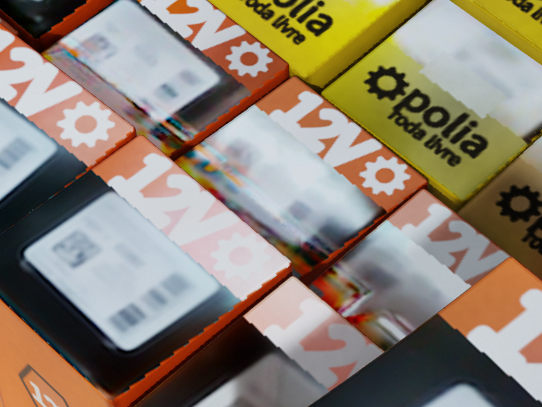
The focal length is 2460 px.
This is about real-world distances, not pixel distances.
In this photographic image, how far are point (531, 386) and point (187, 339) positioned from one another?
0.408ft

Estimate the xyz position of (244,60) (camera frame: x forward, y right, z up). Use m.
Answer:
(0.697, -0.007, 0.041)

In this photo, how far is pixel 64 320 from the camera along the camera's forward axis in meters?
0.615

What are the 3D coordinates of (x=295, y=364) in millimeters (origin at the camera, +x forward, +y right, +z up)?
(603, 6, -40)

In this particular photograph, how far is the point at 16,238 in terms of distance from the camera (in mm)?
632

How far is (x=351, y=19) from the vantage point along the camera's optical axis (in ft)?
2.315

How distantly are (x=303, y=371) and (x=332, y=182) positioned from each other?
0.278ft

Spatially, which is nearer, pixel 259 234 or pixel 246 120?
pixel 259 234

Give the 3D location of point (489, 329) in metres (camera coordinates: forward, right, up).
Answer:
(0.521, 0.046, -0.027)

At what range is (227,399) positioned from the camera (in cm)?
59.8

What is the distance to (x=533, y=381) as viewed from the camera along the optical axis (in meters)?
0.512

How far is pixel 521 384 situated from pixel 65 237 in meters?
0.162

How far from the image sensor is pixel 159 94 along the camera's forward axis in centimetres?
69.1

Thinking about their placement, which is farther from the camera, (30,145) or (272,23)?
(272,23)

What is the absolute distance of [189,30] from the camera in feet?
2.313

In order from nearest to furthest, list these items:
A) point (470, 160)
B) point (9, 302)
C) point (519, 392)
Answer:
point (519, 392) → point (9, 302) → point (470, 160)

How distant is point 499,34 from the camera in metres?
0.701

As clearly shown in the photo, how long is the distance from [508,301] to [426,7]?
0.656 ft

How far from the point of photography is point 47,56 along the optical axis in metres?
0.701

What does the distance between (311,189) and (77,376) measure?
0.098 m

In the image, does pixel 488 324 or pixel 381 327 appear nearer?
pixel 488 324

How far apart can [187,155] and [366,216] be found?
0.054 m

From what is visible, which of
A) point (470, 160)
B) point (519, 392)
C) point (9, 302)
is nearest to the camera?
point (519, 392)
